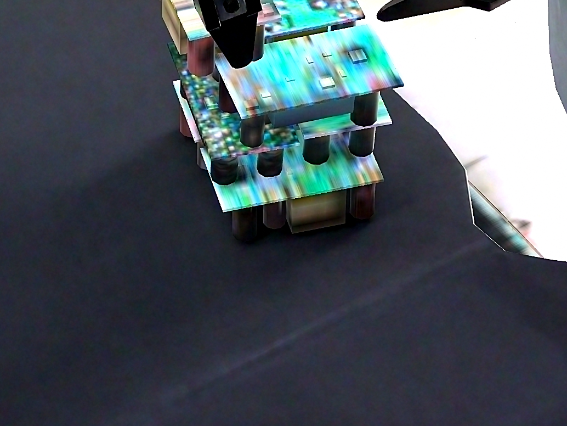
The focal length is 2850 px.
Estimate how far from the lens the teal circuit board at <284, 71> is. Around 1.015 meters
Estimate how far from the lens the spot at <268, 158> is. Around 1.039 meters
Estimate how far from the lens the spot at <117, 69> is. Around 1.119 meters
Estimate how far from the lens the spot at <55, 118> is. Around 1.099 meters
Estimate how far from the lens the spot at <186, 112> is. Around 1.070 meters
